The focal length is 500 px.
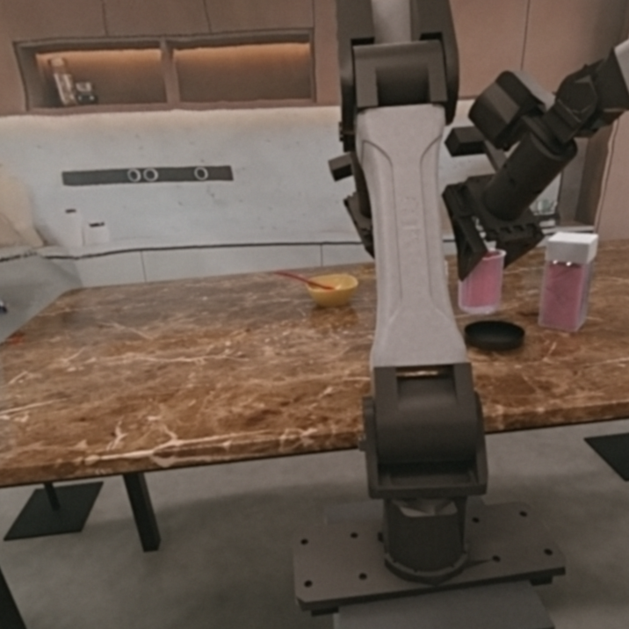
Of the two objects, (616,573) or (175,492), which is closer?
(616,573)

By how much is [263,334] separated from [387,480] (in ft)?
1.681

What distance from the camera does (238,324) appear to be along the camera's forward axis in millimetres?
882

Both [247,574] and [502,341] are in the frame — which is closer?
[502,341]

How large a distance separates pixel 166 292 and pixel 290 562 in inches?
30.30

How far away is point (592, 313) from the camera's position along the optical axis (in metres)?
0.812

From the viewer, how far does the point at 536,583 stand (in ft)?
1.184

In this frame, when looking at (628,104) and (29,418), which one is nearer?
(628,104)

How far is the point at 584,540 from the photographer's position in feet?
4.208

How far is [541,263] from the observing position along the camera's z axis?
1090 mm

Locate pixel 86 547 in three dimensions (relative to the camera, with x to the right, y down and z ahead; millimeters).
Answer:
(-642, 659, 1398)

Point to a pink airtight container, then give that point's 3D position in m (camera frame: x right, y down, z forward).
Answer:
(560,282), at (0.363, -0.046, 0.738)

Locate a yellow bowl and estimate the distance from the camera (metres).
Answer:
[340, 281], 0.984 metres

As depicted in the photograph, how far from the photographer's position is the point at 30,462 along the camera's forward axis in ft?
1.770

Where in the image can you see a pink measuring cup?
(472, 292)

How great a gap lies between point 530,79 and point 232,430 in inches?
20.00

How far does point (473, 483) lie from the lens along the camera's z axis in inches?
13.21

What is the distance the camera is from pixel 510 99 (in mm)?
555

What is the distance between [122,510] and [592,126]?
1557 millimetres

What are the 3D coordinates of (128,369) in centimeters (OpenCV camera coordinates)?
(-27.3, 8.2, 74.3)
